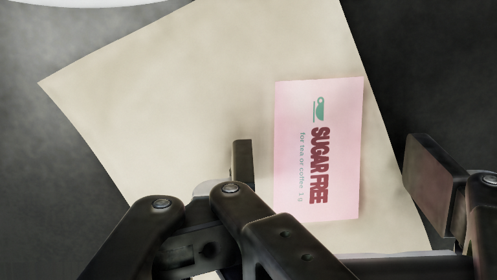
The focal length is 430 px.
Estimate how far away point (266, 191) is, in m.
0.177
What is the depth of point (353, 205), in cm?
17.7
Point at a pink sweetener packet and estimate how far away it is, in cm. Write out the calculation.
Pixel: (306, 128)
Edge pixels: (273, 148), (360, 150)
Apparent span = √((360 - 273)² + (150 - 148)²) = 87 px
Actual span ≈ 3.3 cm
Distance = focal length · actual span / apparent span = 430 · 3.3 / 87 = 16.3 cm
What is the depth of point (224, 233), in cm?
11.8
